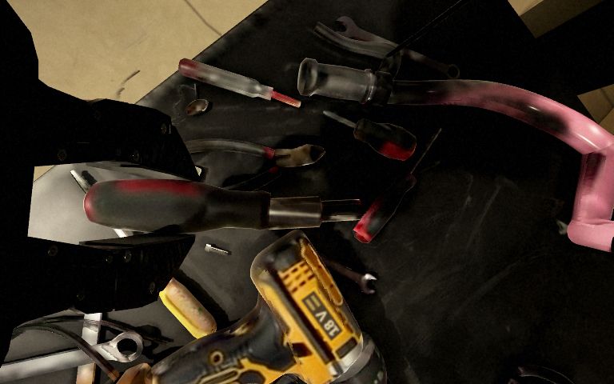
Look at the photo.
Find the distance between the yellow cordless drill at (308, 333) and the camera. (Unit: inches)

9.8 inches

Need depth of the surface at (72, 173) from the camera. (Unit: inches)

10.5 inches

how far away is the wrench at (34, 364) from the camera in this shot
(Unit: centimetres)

25.7 centimetres

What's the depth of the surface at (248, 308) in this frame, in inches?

11.9 inches

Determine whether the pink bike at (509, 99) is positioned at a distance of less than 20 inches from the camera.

Yes

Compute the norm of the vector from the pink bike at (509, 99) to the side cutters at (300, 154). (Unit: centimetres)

18.1 centimetres

